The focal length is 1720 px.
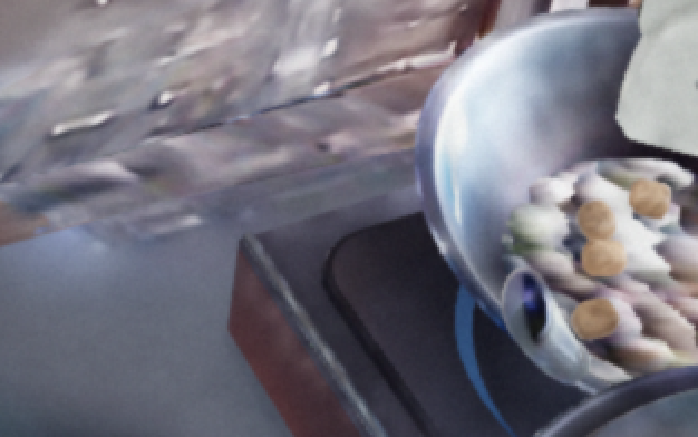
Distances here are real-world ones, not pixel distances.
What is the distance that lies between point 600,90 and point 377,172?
222 mm

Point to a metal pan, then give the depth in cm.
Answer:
(567, 72), 90.8 cm

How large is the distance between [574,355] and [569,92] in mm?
231

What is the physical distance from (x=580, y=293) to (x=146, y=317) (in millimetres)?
273

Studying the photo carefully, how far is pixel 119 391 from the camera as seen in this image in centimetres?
95.7

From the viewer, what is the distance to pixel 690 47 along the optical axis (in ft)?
2.462

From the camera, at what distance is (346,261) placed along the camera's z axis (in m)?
0.893

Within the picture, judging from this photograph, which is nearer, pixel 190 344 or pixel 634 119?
pixel 634 119

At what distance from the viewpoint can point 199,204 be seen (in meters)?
1.065

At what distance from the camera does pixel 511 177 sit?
888mm

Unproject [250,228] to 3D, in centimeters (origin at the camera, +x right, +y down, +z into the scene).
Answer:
(-6.0, 0.6, 105.6)

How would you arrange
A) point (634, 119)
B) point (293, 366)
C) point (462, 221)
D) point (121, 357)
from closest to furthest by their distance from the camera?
point (634, 119)
point (462, 221)
point (293, 366)
point (121, 357)

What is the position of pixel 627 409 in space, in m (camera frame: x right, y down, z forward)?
(0.095, 0.065, 0.592)

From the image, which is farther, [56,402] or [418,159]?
[56,402]

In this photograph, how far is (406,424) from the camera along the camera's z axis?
843 millimetres

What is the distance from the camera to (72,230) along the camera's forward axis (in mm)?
1036

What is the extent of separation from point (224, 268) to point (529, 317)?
0.390m

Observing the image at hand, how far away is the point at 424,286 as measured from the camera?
0.890 m
